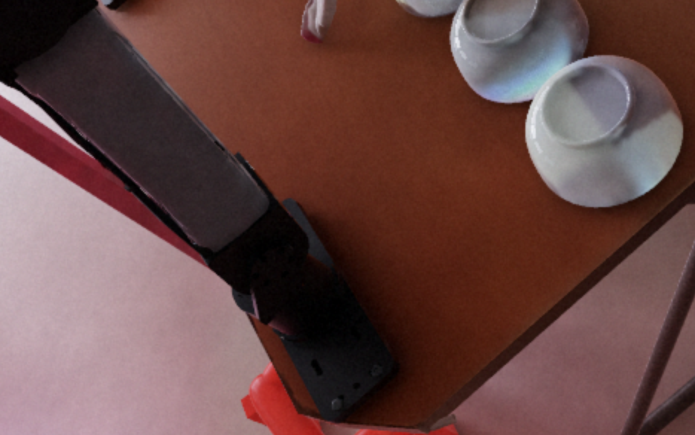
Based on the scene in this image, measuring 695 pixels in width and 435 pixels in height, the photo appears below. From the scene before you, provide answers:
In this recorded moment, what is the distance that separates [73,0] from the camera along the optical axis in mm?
422

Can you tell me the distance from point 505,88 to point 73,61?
35.7 cm

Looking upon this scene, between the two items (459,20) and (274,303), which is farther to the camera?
(459,20)

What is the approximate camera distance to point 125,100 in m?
0.496

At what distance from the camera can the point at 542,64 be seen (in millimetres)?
676

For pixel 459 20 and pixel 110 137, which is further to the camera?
pixel 459 20

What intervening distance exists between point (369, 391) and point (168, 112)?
10.33 inches

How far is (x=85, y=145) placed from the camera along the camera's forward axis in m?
0.526

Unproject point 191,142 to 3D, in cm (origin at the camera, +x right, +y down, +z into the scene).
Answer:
(-9.3, -4.5, 53.7)

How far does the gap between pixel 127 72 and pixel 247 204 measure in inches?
5.11

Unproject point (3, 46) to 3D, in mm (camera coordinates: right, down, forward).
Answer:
(-158, -79, 420)

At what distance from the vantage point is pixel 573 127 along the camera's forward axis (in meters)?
0.615

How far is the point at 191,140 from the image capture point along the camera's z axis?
53.6cm

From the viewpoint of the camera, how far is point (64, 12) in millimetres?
424

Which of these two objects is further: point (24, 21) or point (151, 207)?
point (151, 207)

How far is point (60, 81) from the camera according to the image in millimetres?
464

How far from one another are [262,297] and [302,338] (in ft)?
0.281
